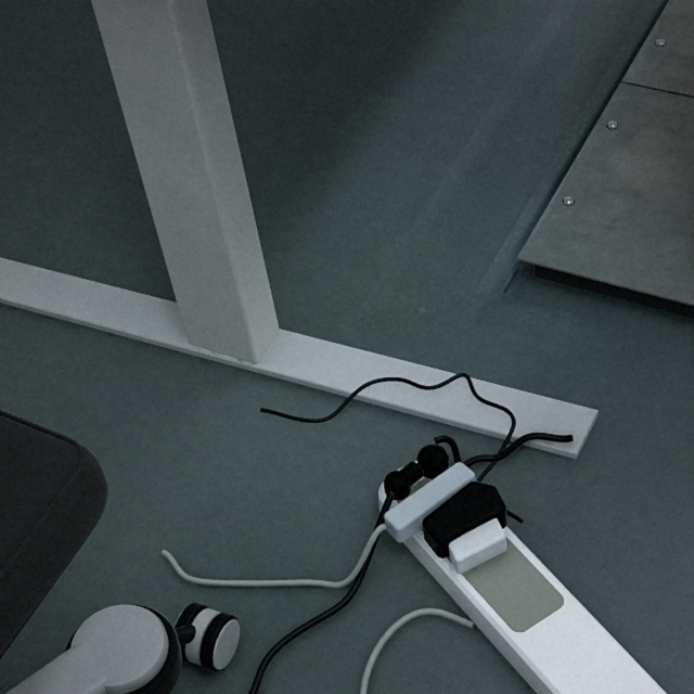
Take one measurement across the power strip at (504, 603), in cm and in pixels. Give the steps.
True size ≈ 7.9 cm
Edge pixels: (479, 627), (545, 566)
Apparent size = √((545 − 479)² + (627 − 566)²) = 90 px
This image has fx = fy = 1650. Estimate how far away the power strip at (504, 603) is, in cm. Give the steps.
Distance from the camera = focal length × true size / apparent size = 1650 × 7.9 / 90 = 144.8 cm
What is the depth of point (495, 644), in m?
1.444
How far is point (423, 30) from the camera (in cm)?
206.1
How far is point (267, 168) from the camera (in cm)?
192.0
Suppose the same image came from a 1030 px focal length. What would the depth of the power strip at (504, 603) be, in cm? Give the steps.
Distance from the camera = focal length × true size / apparent size = 1030 × 7.9 / 90 = 90.4 cm
